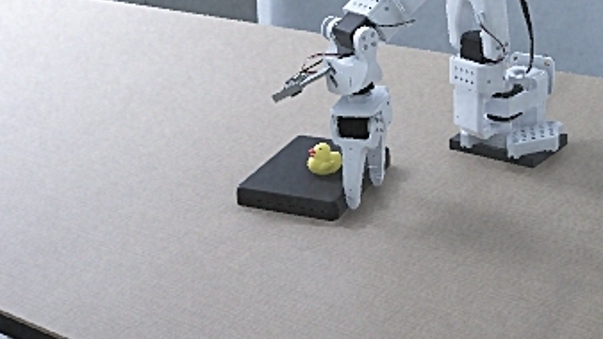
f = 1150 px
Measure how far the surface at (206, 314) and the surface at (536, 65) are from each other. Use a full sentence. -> In the real scene, the surface at (206, 314) and the surface at (536, 65) are separated by 0.51 meters, point to point.
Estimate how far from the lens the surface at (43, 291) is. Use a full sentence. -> The surface at (43, 291) lies at roughly 1.01 meters from the camera.
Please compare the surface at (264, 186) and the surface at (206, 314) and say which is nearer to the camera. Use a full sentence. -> From the camera's viewpoint, the closer of the surface at (264, 186) and the surface at (206, 314) is the surface at (206, 314).
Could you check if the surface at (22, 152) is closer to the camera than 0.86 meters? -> No.
